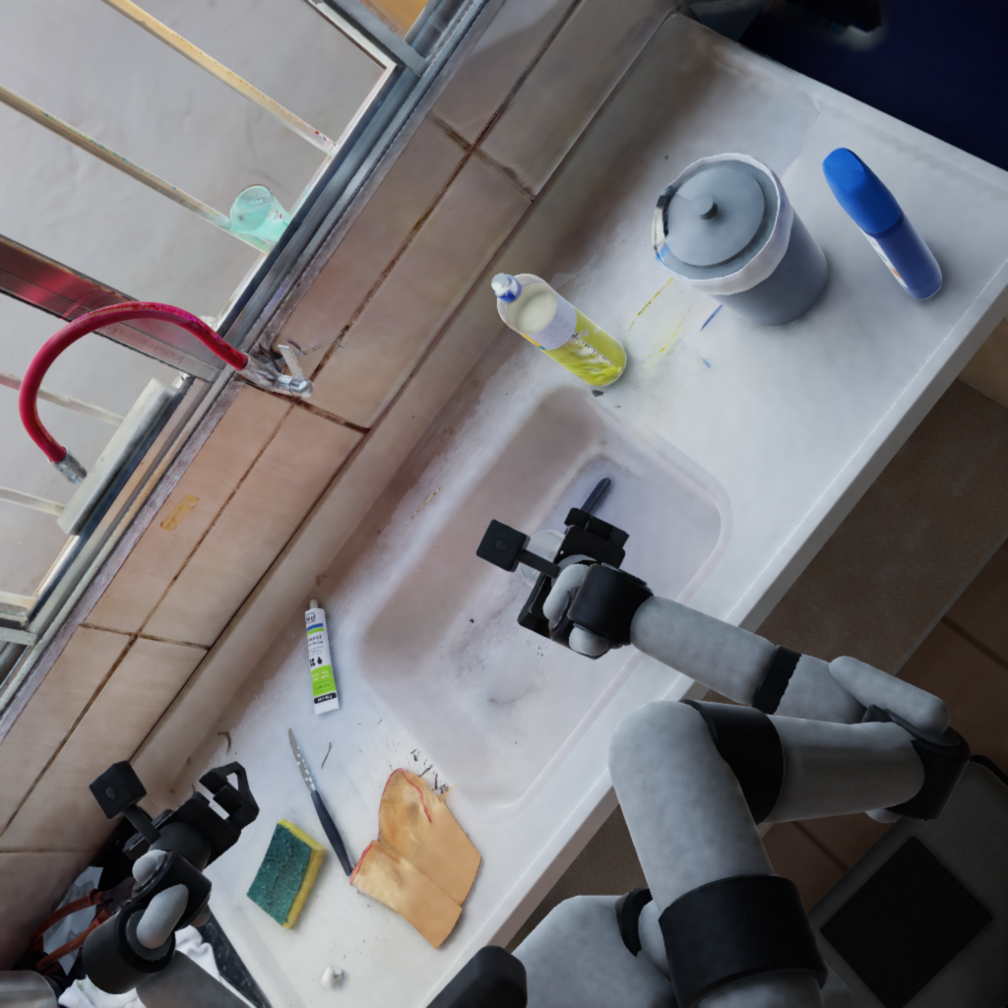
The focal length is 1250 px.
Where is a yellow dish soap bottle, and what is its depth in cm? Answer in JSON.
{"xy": [543, 321], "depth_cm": 131.1}
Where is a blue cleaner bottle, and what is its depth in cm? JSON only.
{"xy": [881, 223], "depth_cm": 112.9}
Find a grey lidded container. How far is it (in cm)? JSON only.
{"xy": [787, 291], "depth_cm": 128.5}
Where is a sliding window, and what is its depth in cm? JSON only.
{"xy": [429, 18], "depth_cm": 130.7}
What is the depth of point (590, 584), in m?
1.128
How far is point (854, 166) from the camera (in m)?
1.104
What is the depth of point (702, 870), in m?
0.801
